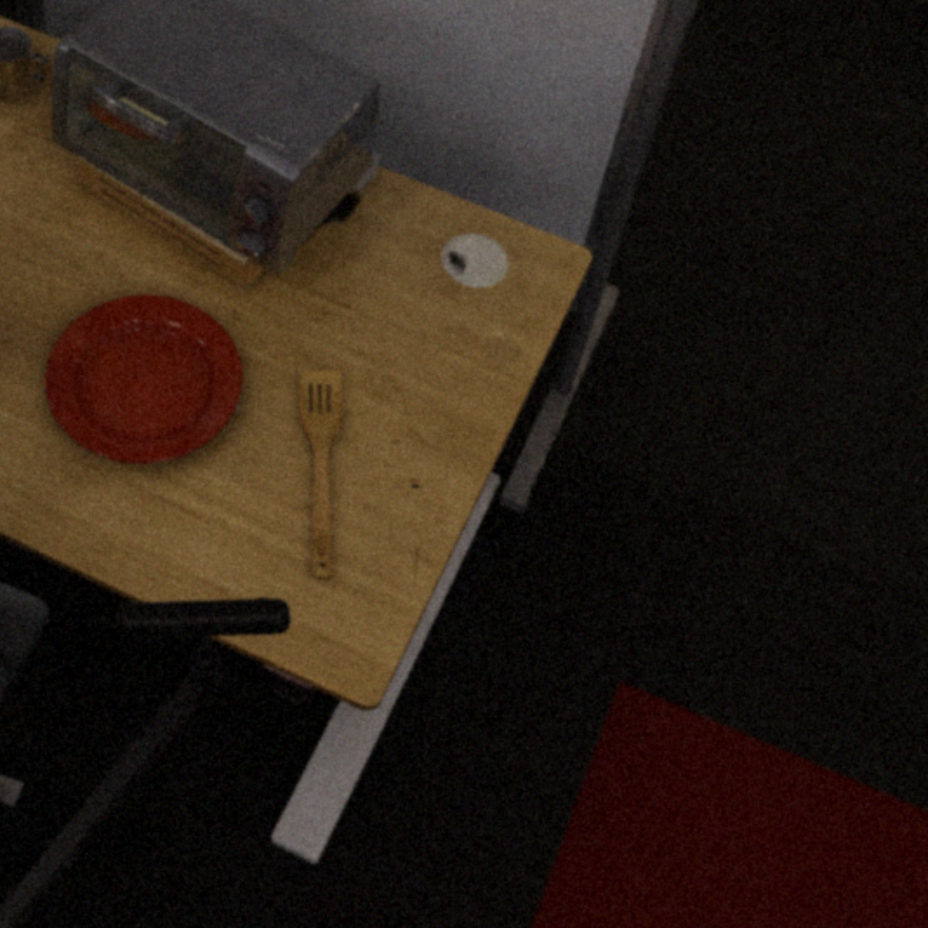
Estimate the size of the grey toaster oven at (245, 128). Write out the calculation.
True size ≈ 43.1 cm
Opposite edges: (74, 27), (352, 192)
Size in the image = √((352 - 74)² + (192 - 27)²) = 323 px
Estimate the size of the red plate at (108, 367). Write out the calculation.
True size ≈ 25.6 cm
Opposite edges: (45, 379), (243, 379)
Size in the image = 243 - 45 = 198 px
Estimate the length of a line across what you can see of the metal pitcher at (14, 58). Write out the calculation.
True size ≈ 10.5 cm
Opposite edges: (11, 28), (20, 100)
Size in the image = √((20 - 11)² + (100 - 28)²) = 73 px
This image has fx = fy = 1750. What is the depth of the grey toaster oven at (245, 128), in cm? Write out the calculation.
Depth = focal length · true size / size in the image = 1750 · 43.1 / 323 = 233.5 cm
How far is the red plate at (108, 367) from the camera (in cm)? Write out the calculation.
Depth = focal length · true size / size in the image = 1750 · 25.6 / 198 = 226.3 cm
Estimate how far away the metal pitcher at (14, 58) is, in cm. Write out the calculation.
Depth = focal length · true size / size in the image = 1750 · 10.5 / 73 = 251.7 cm
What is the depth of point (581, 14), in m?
2.393
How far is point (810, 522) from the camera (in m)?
3.002
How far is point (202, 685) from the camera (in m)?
1.808
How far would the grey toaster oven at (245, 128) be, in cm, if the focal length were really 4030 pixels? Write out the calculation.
Depth = focal length · true size / size in the image = 4030 · 43.1 / 323 = 537.7 cm
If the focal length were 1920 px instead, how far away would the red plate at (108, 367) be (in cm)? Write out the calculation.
Depth = focal length · true size / size in the image = 1920 · 25.6 / 198 = 248.2 cm
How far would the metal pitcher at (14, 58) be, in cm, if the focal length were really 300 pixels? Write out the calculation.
Depth = focal length · true size / size in the image = 300 · 10.5 / 73 = 43.2 cm
